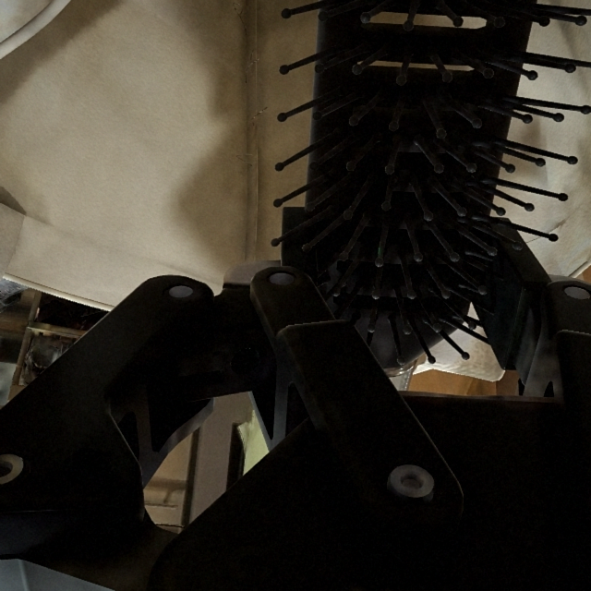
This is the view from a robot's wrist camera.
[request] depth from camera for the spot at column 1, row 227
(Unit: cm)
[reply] The spot at column 1, row 227 sits about 26 centimeters away.
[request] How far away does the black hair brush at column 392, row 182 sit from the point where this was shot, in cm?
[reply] Roughly 14 centimeters from the viewpoint.
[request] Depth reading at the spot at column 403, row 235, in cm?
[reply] 16 centimeters, roughly.
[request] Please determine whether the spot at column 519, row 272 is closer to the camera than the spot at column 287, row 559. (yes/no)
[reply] no
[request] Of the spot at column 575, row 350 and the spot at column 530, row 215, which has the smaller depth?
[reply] That's the spot at column 575, row 350.
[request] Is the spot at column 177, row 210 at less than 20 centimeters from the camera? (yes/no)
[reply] no
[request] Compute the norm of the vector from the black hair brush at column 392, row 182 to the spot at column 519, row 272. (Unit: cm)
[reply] 3 centimeters or so.
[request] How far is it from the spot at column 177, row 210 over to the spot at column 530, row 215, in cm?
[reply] 17 centimeters or so.
